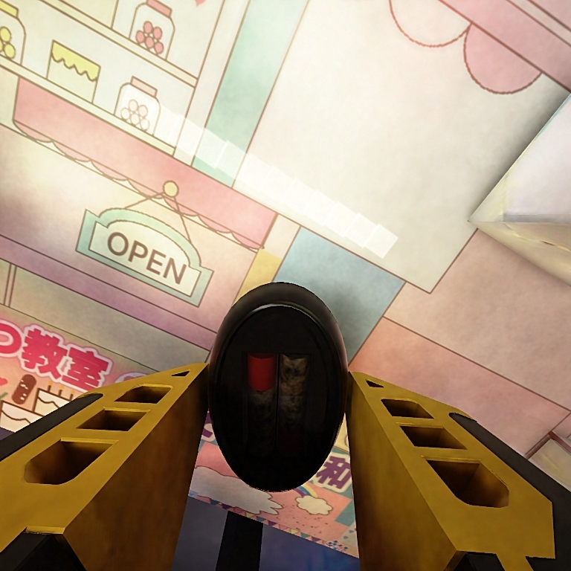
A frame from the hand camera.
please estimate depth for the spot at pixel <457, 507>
3.6 centimetres.

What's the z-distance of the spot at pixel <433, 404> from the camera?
6.7 centimetres.

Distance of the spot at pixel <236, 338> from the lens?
7.3 centimetres.

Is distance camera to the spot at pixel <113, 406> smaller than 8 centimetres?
Yes.

